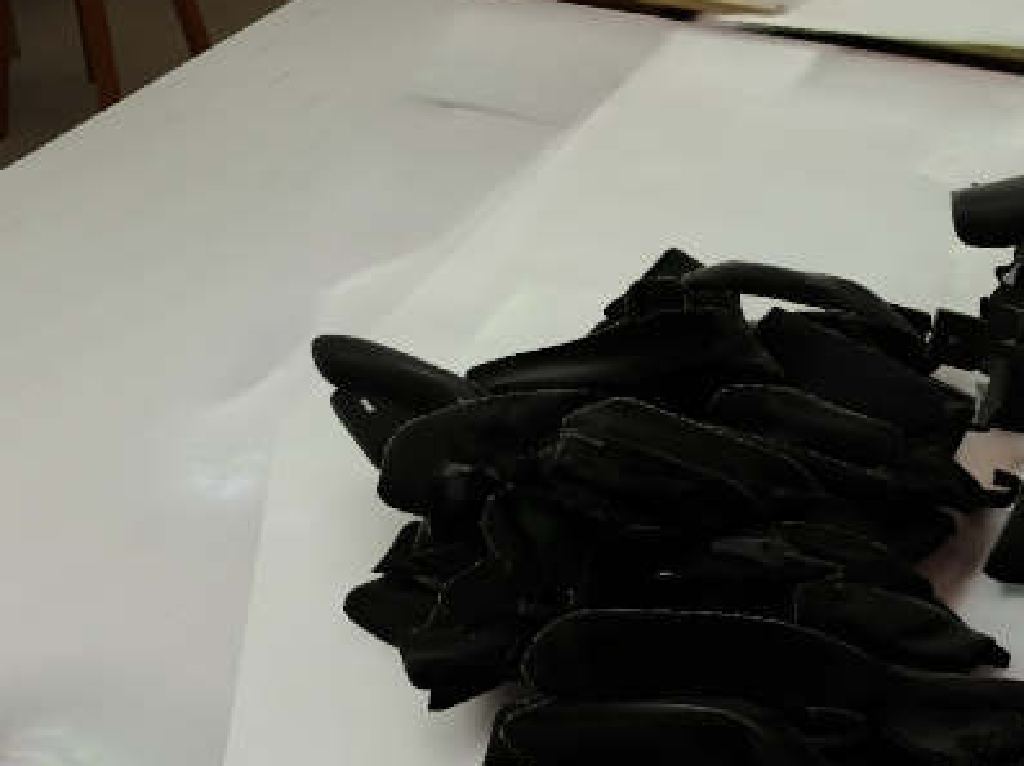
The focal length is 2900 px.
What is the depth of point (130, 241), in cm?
307.6
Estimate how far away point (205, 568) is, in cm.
249.8
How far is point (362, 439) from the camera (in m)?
2.440
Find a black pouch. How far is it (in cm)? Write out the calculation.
Location: (888, 630)
Endpoints: (797, 595), (987, 659)
Apparent size = √((987 − 797)² + (659 − 595)²) = 200 px
Real size ≈ 15.4 cm
Depth = focal length × real size / apparent size = 2900 × 15.4 / 200 = 223.3 cm
